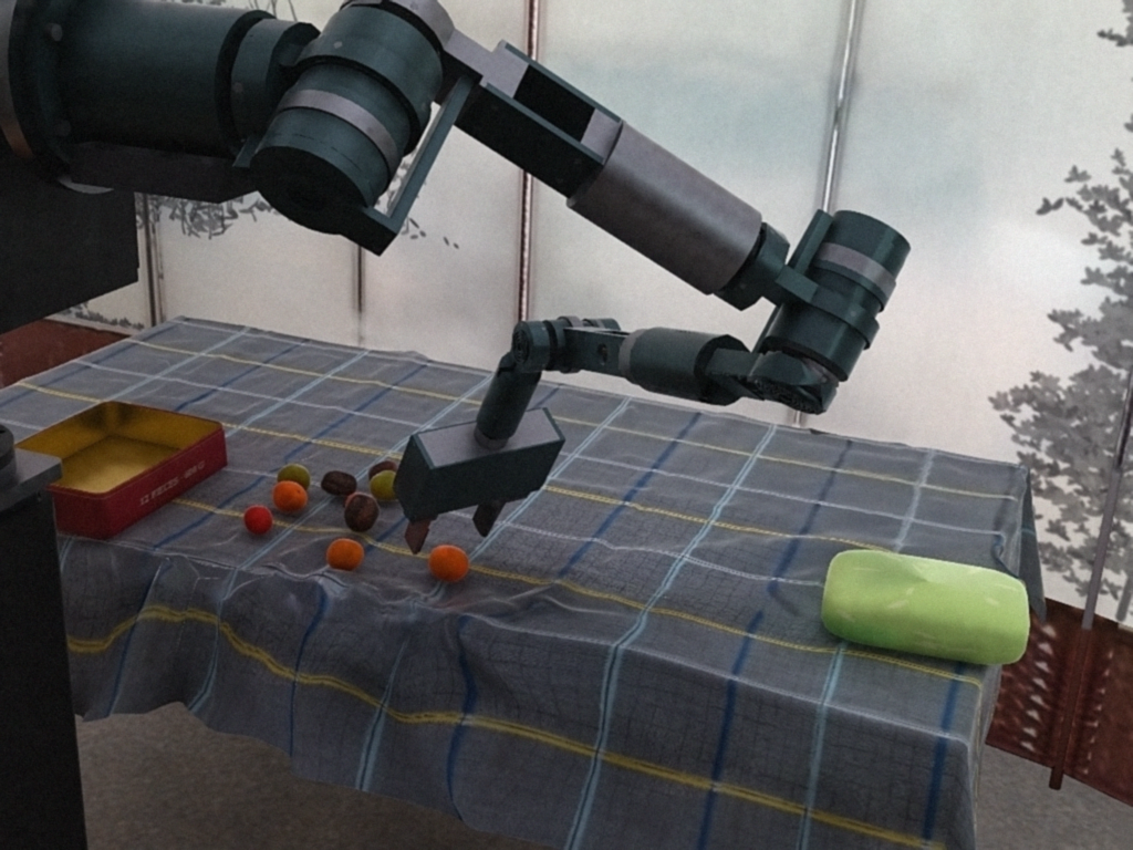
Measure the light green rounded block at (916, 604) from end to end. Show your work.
Physical size: about 19.6 cm
Endpoints: (824, 589), (1029, 624)
Size in the image = sqrt((1029 - 824)^2 + (624 - 589)^2) = 208 px
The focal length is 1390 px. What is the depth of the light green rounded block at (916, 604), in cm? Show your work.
Distance from the camera = focal length * physical size / size in the image = 1390 * 19.6 / 208 = 131.0 cm
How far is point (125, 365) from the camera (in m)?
1.997
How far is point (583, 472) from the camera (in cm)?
173.0
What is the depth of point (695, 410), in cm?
193.6
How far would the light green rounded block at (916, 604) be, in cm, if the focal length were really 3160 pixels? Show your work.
Distance from the camera = focal length * physical size / size in the image = 3160 * 19.6 / 208 = 297.8 cm
